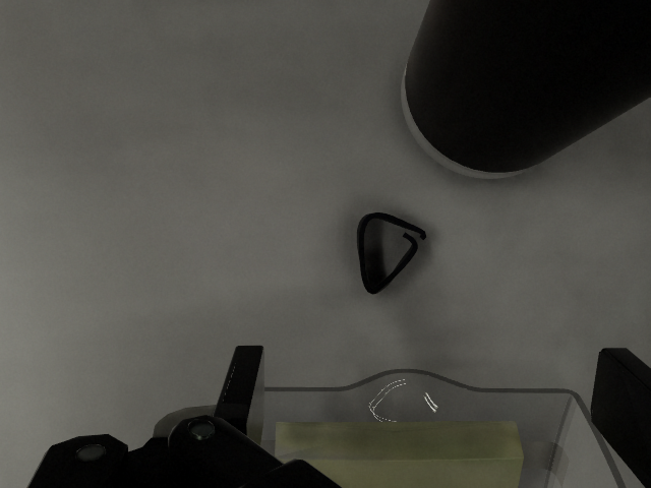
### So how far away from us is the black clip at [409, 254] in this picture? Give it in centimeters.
23.5 centimeters

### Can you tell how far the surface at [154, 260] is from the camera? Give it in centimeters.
24.8 centimeters

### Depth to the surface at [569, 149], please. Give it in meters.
0.254 meters

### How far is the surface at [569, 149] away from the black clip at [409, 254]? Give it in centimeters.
8.4 centimeters

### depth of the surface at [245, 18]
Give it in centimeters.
25.8 centimeters

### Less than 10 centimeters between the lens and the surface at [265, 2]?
no

